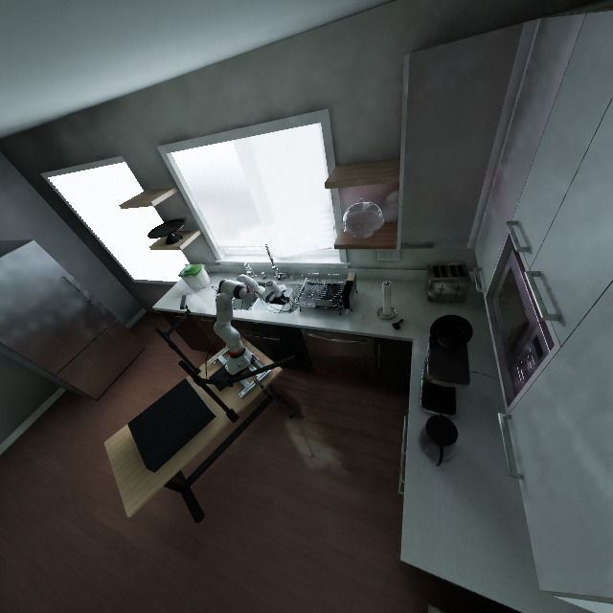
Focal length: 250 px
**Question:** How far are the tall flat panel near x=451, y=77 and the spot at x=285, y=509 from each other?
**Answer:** 9.0 feet

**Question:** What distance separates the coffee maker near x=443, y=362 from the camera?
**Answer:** 3.9 feet

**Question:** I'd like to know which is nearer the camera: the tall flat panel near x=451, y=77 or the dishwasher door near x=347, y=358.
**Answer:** the tall flat panel

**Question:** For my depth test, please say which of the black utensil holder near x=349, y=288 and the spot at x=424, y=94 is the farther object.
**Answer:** the black utensil holder near x=349, y=288

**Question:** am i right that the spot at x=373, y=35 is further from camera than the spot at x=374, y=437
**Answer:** no

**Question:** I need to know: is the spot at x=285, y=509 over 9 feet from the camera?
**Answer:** no

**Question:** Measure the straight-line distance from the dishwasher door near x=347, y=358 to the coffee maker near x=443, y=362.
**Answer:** 3.4 feet

